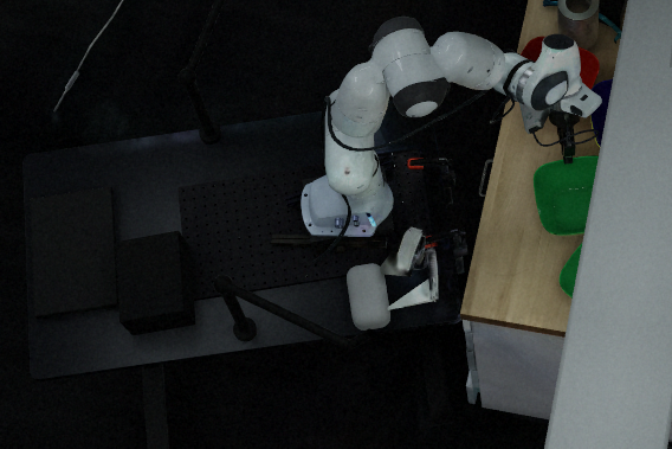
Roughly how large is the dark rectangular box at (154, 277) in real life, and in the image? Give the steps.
Physical size ~ 23.0 cm
Endpoints: (151, 235), (158, 331)
Size in pixels = sqrt((158 - 151)**2 + (331 - 235)**2) = 96 px
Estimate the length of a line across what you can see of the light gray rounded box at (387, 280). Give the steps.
Physical size ~ 22.9 cm
Endpoints: (349, 300), (436, 257)
Size in pixels = sqrt((436 - 349)**2 + (300 - 257)**2) = 97 px
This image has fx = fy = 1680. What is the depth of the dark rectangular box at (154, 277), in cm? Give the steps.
Distance = focal length * physical size / size in pixels = 1680 * 23.0 / 96 = 402.5 cm
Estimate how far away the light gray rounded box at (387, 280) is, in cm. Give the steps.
Distance = focal length * physical size / size in pixels = 1680 * 22.9 / 97 = 396.6 cm
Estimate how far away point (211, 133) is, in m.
4.22
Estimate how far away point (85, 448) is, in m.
4.85
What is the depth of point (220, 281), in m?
3.74
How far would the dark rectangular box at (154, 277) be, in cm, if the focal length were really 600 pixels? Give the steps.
Distance = focal length * physical size / size in pixels = 600 * 23.0 / 96 = 143.8 cm
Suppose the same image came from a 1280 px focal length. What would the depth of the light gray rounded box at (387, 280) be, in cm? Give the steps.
Distance = focal length * physical size / size in pixels = 1280 * 22.9 / 97 = 302.2 cm
